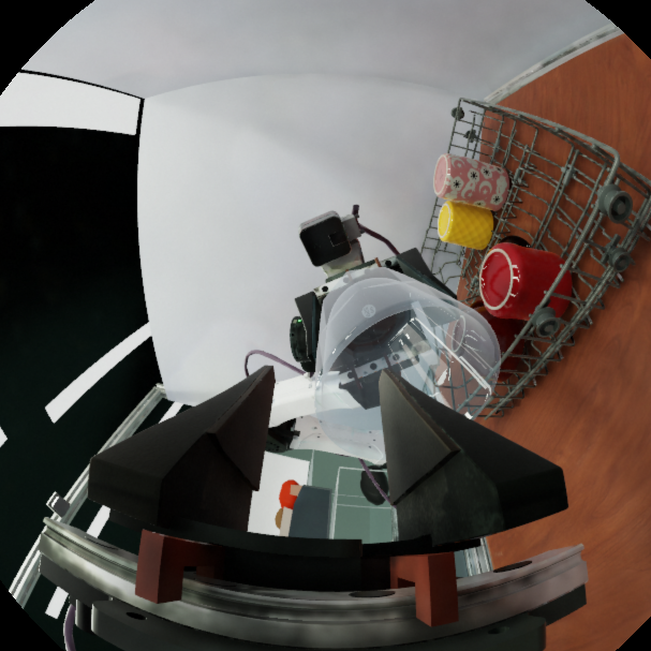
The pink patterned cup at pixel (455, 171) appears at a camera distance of 384 mm.
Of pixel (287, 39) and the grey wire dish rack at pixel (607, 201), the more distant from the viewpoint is pixel (287, 39).
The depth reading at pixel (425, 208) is 640 mm.
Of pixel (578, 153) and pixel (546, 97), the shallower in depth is pixel (578, 153).
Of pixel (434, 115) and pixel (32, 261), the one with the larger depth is pixel (32, 261).
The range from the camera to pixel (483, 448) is 49 mm.
